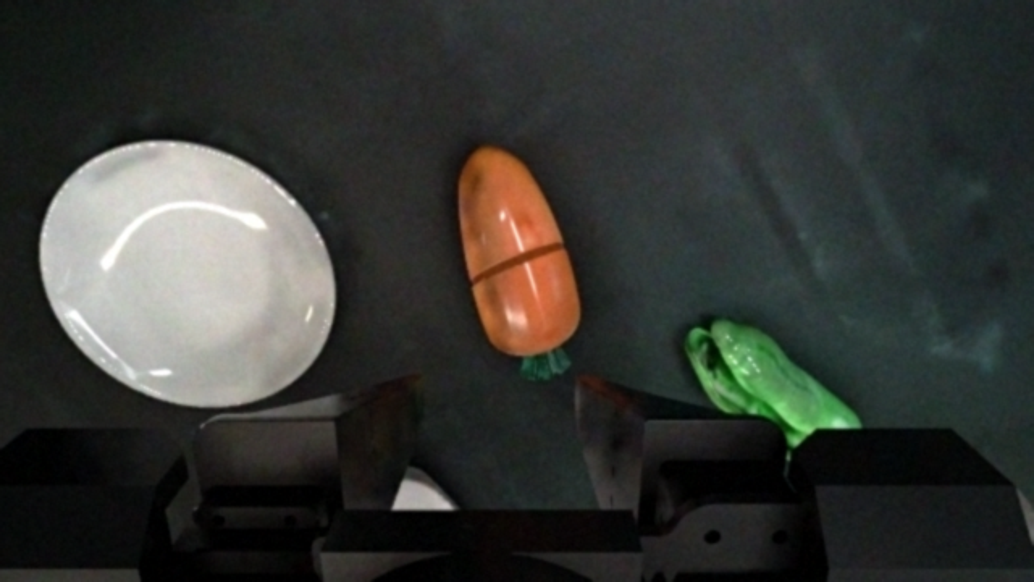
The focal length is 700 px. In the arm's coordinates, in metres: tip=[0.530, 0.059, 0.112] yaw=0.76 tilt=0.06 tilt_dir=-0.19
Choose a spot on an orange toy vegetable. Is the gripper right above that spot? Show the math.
Orange toy vegetable: at (525, 286)
Going straight down, the gripper lands at: (498, 345)
Gap right in the picture ≈ 0.009 m
Gap up in the picture ≈ 0.024 m
Picture right, in the arm's axes = (cos(yaw), sin(yaw)) = (cos(0.76), sin(0.76)) = (0.725, 0.689)
Picture up, in the arm's axes = (-sin(yaw), cos(yaw)) = (-0.689, 0.725)
Move = gap right × picture right + gap up × picture up = 0.009 × (0.725, 0.689) + 0.024 × (-0.689, 0.725) = (-0.010, 0.024) m
Target = tip + move = (0.530, 0.059) + (-0.010, 0.024) = (0.520, 0.083) m
Length of the move = √((-0.010)² + 0.024²) = 0.026 m
Lined up (within 0.02 m)? 0.026 ≥ 0.02, so no
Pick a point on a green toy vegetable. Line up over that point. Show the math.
Green toy vegetable: at (782, 383)
Going straight down, the gripper lands at: (498, 345)
Gap right in the picture ≈ 0.105 m
Gap up in the picture ≈ -0.023 m
Picture right, in the arm's axes = (cos(yaw), sin(yaw)) = (cos(0.76), sin(0.76)) = (0.725, 0.689)
Picture up, in the arm's axes = (-sin(yaw), cos(yaw)) = (-0.689, 0.725)
Move = gap right × picture right + gap up × picture up = 0.105 × (0.725, 0.689) + (-0.023) × (-0.689, 0.725) = (0.092, 0.056) m
Target = tip + move = (0.530, 0.059) + (0.092, 0.056) = (0.622, 0.115) m
Length of the move = √(0.092² + 0.056²) = 0.108 m
Lined up to begin with (within 0.02 m)? 0.108 ≥ 0.02, so no
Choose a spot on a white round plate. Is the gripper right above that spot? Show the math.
White round plate: at (162, 312)
Going straight down, the gripper lands at: (498, 345)
Gap right in the picture ≈ -0.123 m
Gap up in the picture ≈ 0.003 m
Picture right, in the arm's axes = (cos(yaw), sin(yaw)) = (cos(0.76), sin(0.76)) = (0.725, 0.689)
Picture up, in the arm's axes = (-sin(yaw), cos(yaw)) = (-0.689, 0.725)
Move = gap right × picture right + gap up × picture up = -0.123 × (0.725, 0.689) + 0.003 × (-0.689, 0.725) = (-0.091, -0.083) m
Target = tip + move = (0.530, 0.059) + (-0.091, -0.083) = (0.439, -0.024) m
Length of the move = √((-0.091)² + (-0.083)²) = 0.123 m
Lined up (within 0.02 m)? 0.123 ≥ 0.02, so no
